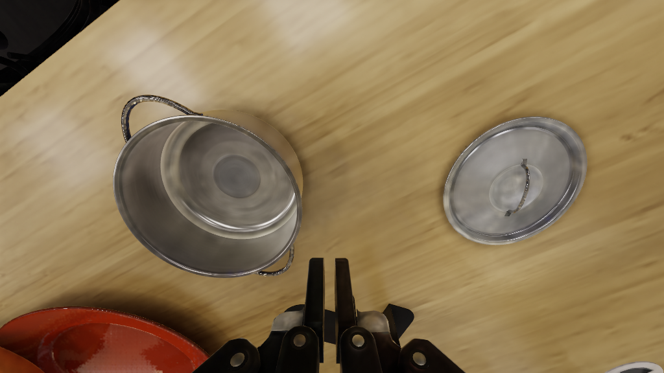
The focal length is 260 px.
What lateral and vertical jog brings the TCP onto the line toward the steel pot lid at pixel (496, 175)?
The horizontal and vertical correction to target the steel pot lid at pixel (496, 175) is 13.9 cm right and 1.3 cm up.

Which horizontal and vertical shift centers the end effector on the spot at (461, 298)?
Getting the TCP in line with the spot at (461, 298) takes 14.5 cm right and 14.0 cm down.

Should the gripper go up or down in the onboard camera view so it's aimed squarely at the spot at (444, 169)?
In my own camera frame, to point at the spot at (444, 169) I have to go up.

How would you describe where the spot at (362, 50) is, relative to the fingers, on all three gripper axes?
Using the gripper's own axes, the move from the fingertips to the spot at (362, 50) is 2.2 cm right, 10.6 cm up and 10.8 cm forward.

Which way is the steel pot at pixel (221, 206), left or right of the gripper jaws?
The steel pot at pixel (221, 206) is positioned to the gripper's left.

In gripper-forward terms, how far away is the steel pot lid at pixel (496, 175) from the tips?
Depth-wise, along the approach, the steel pot lid at pixel (496, 175) lies in front of the fingers by 10.1 cm.

